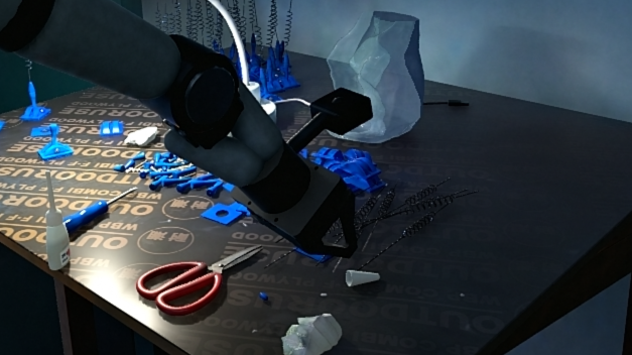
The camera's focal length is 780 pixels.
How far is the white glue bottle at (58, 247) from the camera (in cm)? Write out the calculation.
Actual span ≈ 4.6 cm
Edge pixels: (55, 227), (61, 268)
Span in the image = sqrt((61 - 55)^2 + (268 - 227)^2) = 41 px
Distance = focal length * actual span / span in the image = 780 * 4.6 / 41 = 87.5 cm
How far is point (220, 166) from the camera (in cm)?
64.0
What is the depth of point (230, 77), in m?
0.587
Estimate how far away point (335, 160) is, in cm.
102.6
